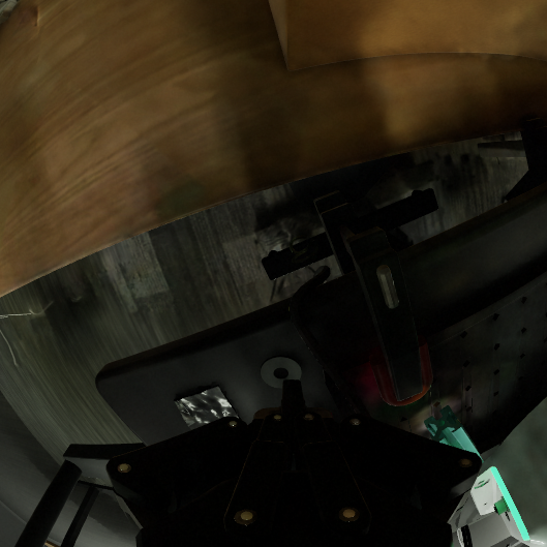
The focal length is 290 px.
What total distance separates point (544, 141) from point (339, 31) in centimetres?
20.9

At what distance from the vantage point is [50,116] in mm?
195

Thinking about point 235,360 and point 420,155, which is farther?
point 420,155

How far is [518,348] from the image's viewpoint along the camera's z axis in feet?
0.49

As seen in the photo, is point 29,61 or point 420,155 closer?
point 29,61

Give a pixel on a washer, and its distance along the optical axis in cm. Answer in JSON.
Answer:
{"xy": [287, 362], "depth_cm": 16.4}

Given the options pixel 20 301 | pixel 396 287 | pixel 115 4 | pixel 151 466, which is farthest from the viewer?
pixel 20 301

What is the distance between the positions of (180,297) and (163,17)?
945 mm

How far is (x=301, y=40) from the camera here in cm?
13.1

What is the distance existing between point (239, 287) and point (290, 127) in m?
0.83

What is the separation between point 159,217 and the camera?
0.738 ft

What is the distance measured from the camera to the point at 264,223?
92.5cm

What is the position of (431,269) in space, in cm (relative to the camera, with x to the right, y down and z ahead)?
(8.6, -0.1, 14.3)

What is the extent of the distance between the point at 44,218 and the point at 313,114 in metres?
0.27

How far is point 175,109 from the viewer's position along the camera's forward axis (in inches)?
7.68

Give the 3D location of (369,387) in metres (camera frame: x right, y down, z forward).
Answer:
(0.056, 0.068, 0.158)

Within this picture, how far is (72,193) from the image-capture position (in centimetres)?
22.0

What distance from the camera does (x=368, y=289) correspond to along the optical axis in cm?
11.0
